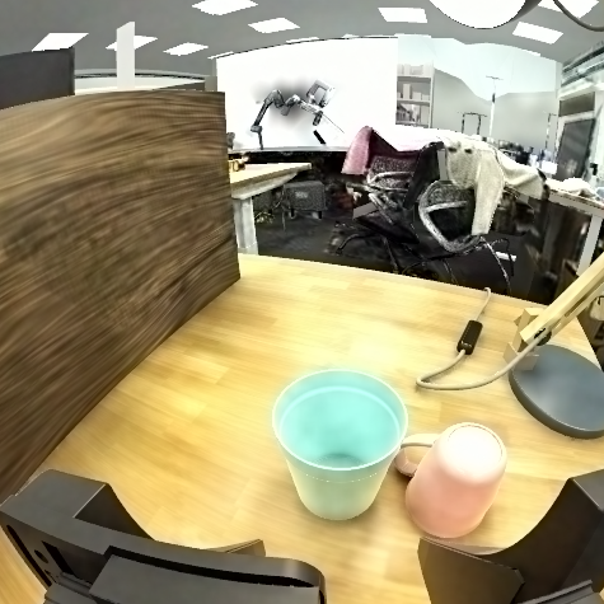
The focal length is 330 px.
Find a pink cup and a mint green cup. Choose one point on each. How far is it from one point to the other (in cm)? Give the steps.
Pink cup: at (444, 490), depth ≈ 17.4 cm
Mint green cup: at (350, 446), depth ≈ 24.1 cm
Difference in the image plane ≈ 5.3 cm
Depth difference = 24.1 - 17.4 = 6.7 cm
Distance = sqrt(difference in the image plane^2 + depth difference^2) = sqrt(5.3^2 + 6.7^2) = 8.5 cm
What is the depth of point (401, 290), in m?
0.486
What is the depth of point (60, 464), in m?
0.217
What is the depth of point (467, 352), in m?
0.353
